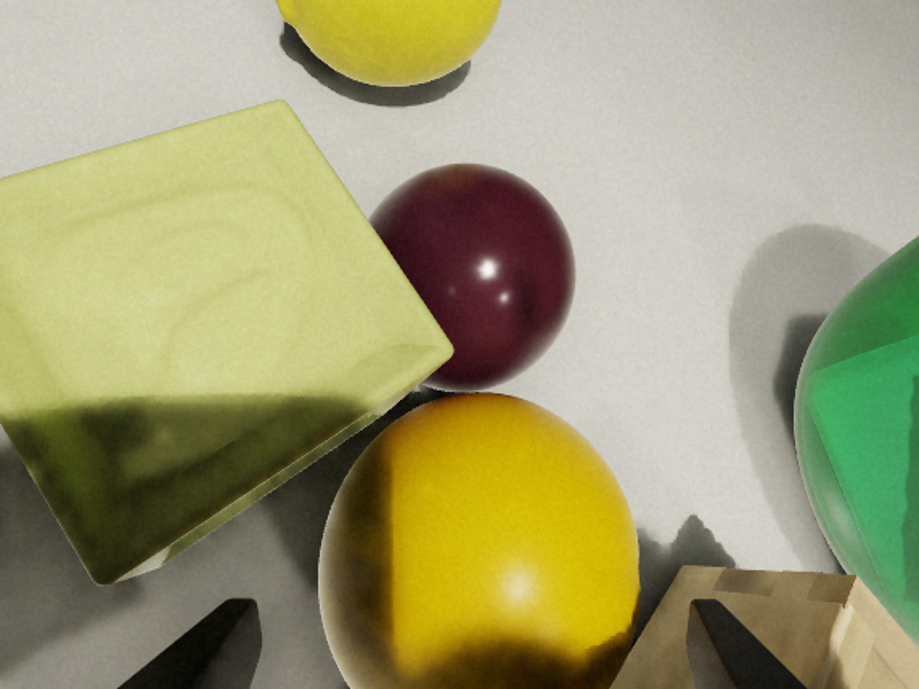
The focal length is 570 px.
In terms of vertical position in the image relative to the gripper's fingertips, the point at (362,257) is further up.
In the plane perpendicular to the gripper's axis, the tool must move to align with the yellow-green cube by 0.05 meters to the left and 0.05 meters up.
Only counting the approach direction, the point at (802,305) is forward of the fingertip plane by 0.14 meters.
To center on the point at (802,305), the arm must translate right.
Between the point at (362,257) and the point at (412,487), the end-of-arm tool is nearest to the point at (412,487).
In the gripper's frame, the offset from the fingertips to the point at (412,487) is 0.01 meters to the left, 0.02 meters up and 0.01 meters forward.
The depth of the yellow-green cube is 0.08 meters.
